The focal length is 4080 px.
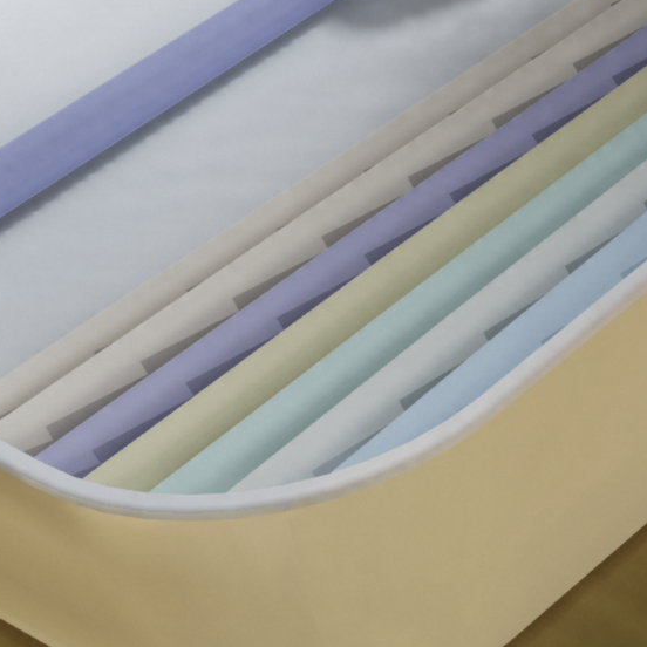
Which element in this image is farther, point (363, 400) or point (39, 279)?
point (39, 279)

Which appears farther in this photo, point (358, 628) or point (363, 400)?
point (363, 400)

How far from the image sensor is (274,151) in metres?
0.554

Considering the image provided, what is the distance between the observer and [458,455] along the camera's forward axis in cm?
43.8

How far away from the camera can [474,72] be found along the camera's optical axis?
1.799 feet

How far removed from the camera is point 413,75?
56.2cm

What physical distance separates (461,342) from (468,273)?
1.4 centimetres

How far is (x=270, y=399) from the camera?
49.9 cm

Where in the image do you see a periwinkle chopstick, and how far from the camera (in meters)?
[280,6], 0.573 meters

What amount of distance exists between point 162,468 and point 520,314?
0.050 metres

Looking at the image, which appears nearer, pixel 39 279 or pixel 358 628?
pixel 358 628

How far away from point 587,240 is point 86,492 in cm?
10.1

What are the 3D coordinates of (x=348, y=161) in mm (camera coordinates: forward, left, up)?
(536, -3, 21)

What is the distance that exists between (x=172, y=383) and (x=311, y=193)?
0.041m

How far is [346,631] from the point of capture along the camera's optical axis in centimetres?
44.8

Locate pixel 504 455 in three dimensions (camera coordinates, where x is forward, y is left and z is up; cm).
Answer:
(44.4, -2.0, -1.4)

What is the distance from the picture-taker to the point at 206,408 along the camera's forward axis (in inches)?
19.62

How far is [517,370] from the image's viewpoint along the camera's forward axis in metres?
0.440
